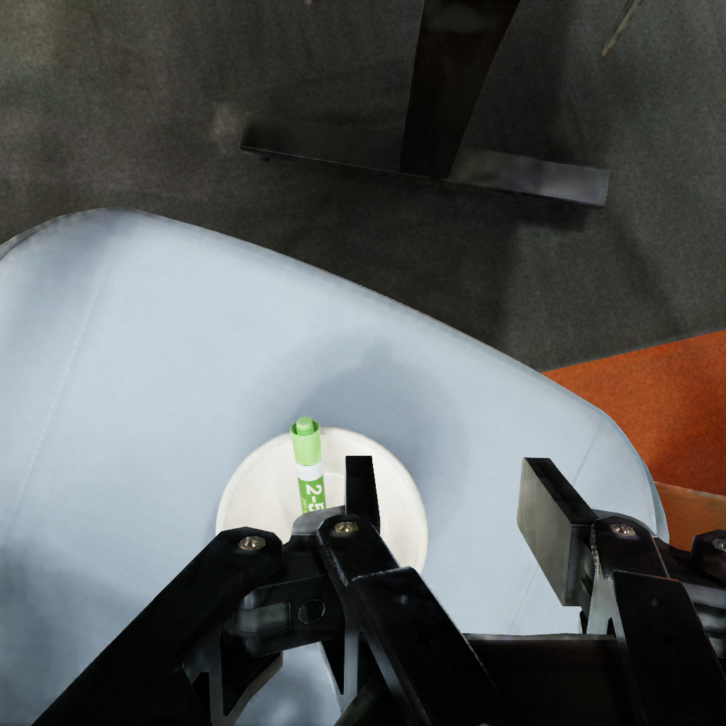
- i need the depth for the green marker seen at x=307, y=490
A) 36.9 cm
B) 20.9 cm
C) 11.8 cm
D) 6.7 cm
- A
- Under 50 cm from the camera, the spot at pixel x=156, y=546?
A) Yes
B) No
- A
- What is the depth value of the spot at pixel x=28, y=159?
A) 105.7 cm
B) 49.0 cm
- A
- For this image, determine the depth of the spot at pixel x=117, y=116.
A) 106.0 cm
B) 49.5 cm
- A
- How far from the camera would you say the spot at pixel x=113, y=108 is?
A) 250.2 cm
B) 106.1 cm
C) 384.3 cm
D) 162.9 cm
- B
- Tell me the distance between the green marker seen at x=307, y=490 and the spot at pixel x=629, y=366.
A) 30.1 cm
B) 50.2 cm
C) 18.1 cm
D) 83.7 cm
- D
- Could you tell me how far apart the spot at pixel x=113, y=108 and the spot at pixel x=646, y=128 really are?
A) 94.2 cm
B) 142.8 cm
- A
